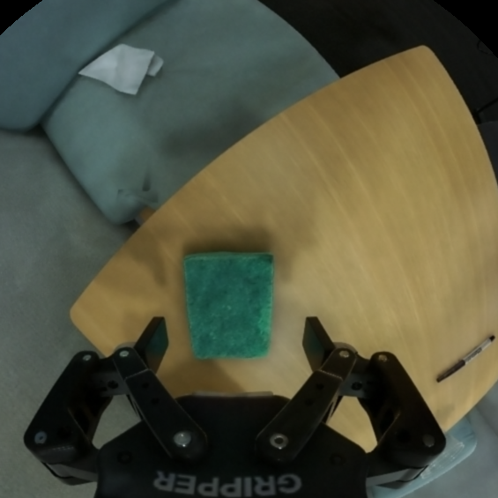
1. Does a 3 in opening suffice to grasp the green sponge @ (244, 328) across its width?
yep
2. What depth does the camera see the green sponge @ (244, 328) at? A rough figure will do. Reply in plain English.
The green sponge @ (244, 328) sits about 7 in away.
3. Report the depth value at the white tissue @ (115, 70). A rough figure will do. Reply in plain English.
Estimated at 12 in.
